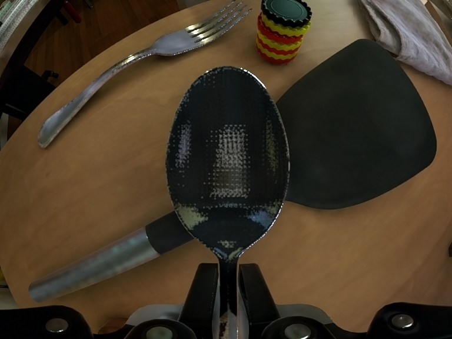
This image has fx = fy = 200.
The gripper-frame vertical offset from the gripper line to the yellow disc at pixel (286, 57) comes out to 12.7 centimetres up.
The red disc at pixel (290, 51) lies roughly 13.9 centimetres from the fingertips.
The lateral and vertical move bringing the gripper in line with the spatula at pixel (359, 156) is 7.6 centimetres right and 5.4 centimetres up.
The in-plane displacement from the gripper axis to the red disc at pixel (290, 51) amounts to 4.3 centimetres right and 12.7 centimetres up.
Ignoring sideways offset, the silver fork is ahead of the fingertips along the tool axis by 4.7 centimetres.
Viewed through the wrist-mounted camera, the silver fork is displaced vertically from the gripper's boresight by 13.9 centimetres up.
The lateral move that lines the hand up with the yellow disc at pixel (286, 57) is 4.1 centimetres right.
